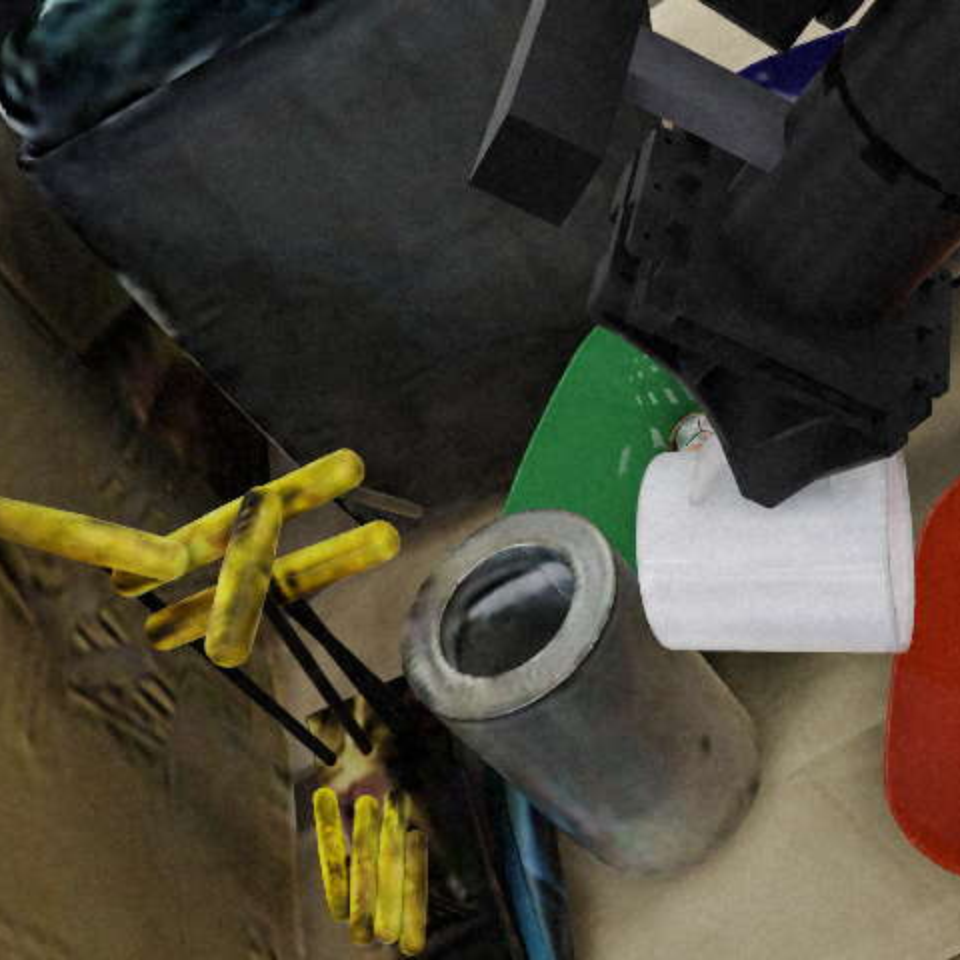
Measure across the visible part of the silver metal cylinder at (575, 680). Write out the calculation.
Physical size: about 18.3 cm
Edge pixels: (448, 553), (731, 836)
Size in pixels = sqrt((731 - 448)^2 + (836 - 553)^2) = 400 px
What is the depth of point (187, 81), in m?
0.70
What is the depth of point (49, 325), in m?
0.82
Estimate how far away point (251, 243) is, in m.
0.75
